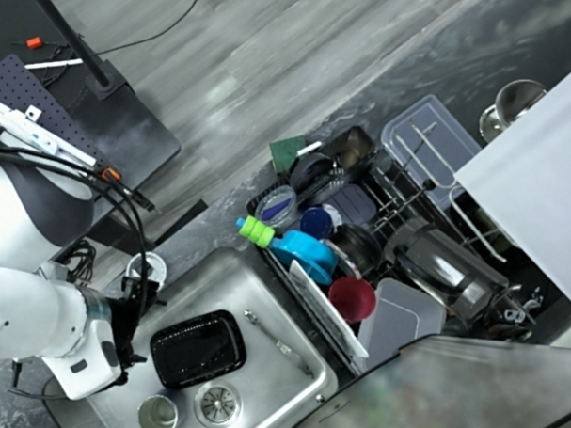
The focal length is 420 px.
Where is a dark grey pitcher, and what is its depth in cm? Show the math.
Position in the image: (456, 284)
Opposite edges: (400, 225), (492, 306)
Size in the image = sqrt((492 - 400)^2 + (306 - 225)^2) = 123 px
Physical size ≈ 19.1 cm
Distance from the camera = focal length * physical size / size in the image = 420 * 19.1 / 123 = 65.2 cm
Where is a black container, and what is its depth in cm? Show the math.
Position in the image: (198, 339)
Opposite edges: (153, 364), (242, 335)
Size in the image = sqrt((242 - 153)^2 + (364 - 335)^2) = 94 px
Physical size ≈ 23.1 cm
Distance from the camera = focal length * physical size / size in the image = 420 * 23.1 / 94 = 103.2 cm
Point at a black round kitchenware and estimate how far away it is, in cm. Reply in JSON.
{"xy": [359, 241], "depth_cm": 68.1}
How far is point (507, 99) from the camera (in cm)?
84.8
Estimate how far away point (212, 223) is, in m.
0.927
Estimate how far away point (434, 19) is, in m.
1.882
